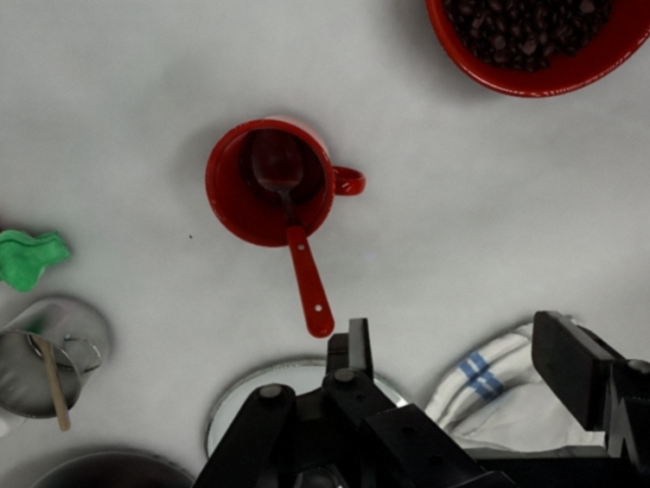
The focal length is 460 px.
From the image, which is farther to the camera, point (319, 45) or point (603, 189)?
point (603, 189)

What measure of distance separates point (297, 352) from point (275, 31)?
0.299 meters

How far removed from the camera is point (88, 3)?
0.355 meters

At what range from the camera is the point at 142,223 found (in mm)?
421

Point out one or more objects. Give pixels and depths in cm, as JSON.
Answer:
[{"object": "green toy vegetable", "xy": [17, 253], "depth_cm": 39.5}, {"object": "spoon", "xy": [267, 163], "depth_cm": 37.5}]

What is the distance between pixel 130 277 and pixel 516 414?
0.399 metres

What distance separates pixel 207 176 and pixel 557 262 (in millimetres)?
319

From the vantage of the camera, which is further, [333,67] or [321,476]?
[321,476]

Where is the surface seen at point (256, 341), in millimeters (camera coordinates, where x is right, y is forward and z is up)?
(-70, 464, -99)

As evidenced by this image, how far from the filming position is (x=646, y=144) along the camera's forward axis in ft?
1.246

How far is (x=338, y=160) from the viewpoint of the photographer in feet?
1.291

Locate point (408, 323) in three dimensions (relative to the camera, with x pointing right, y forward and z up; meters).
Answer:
(0.082, 0.450, -0.078)

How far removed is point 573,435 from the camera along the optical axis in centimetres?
46.2

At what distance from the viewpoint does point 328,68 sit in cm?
36.6

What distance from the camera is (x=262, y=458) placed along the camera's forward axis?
90 mm

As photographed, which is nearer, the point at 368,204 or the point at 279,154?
the point at 279,154

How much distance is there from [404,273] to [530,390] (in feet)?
0.558

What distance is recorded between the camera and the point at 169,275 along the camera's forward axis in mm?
440
